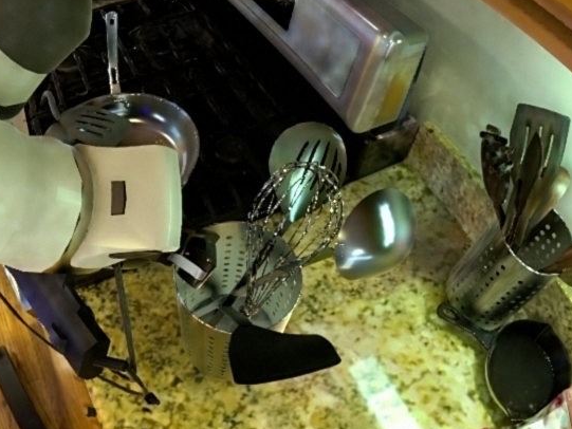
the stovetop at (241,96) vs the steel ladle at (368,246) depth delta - 0.428 meters
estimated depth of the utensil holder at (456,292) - 0.625 meters
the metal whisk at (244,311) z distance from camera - 0.471 meters
